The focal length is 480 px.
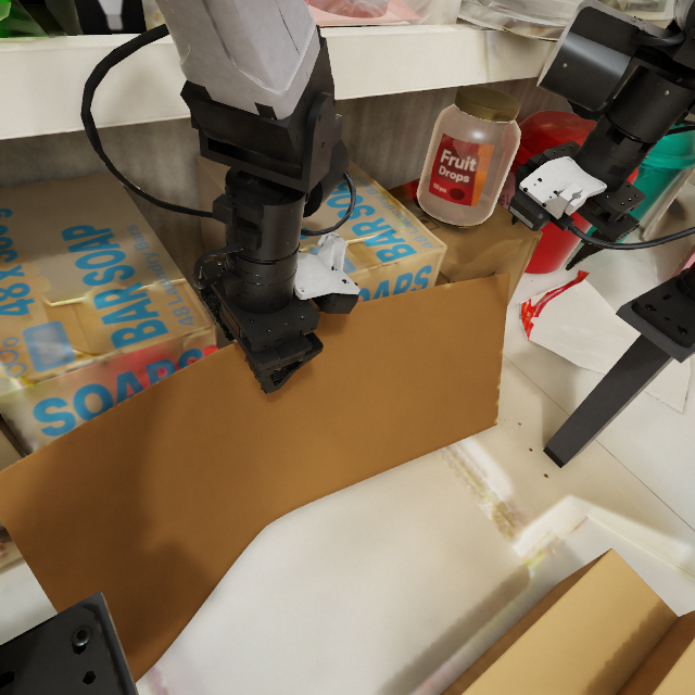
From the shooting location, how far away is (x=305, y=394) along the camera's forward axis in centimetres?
59.1

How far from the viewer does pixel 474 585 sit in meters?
0.64

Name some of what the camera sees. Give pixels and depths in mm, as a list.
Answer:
- candy jar [464,165]: 771 mm

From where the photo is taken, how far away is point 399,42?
44.8cm

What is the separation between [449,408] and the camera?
74.0 cm

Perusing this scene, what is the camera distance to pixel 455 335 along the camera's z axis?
0.68 metres

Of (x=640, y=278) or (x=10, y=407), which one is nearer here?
(x=10, y=407)

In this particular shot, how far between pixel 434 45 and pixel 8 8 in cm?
35.6

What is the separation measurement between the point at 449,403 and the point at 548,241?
53.8 centimetres

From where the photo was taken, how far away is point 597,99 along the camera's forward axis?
1.414 feet

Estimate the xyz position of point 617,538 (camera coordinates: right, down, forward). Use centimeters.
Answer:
(40.0, 28.3, 71.7)

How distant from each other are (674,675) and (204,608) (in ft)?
1.57

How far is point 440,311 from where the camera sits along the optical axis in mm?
649

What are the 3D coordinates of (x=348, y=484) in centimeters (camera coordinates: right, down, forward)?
(0.1, 19.8, 69.8)

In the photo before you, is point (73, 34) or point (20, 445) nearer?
point (73, 34)

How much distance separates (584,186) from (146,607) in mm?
609

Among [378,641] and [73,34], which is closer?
[73,34]

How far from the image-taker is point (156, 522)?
1.592 feet
